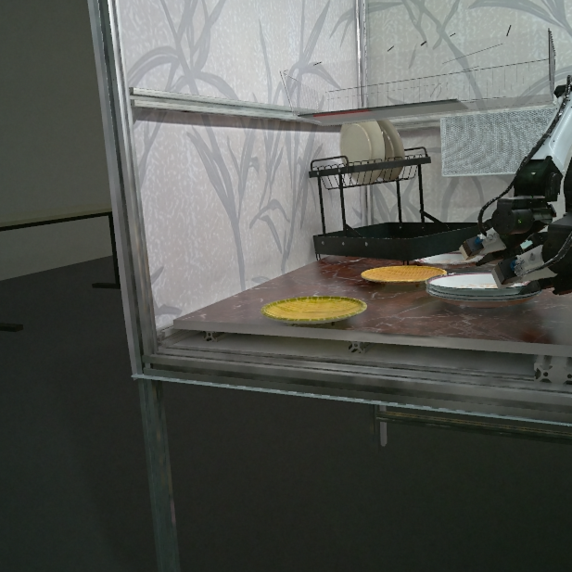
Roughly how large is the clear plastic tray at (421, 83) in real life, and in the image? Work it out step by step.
Real size ≈ 35.0 cm
Opposite edges: (284, 88), (555, 62)
Size in the image = √((555 − 284)² + (88 − 62)²) = 272 px
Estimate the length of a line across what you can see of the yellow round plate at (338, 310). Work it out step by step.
Real size ≈ 17.2 cm
Opposite edges: (260, 311), (364, 311)
Size in the image = 364 − 260 = 104 px
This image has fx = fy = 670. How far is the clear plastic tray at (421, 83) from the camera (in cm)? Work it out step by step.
Distance = focal length × real size ÷ size in the image = 670 × 35.0 ÷ 272 = 86.2 cm
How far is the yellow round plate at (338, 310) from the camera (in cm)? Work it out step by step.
Distance = focal length × real size ÷ size in the image = 670 × 17.2 ÷ 104 = 110.8 cm
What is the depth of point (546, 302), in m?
1.172
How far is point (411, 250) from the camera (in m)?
1.520
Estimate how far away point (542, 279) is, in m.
1.036
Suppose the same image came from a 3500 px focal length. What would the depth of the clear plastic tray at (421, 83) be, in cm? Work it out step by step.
Distance = focal length × real size ÷ size in the image = 3500 × 35.0 ÷ 272 = 450.4 cm
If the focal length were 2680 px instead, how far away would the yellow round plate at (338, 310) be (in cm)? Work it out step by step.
Distance = focal length × real size ÷ size in the image = 2680 × 17.2 ÷ 104 = 443.2 cm
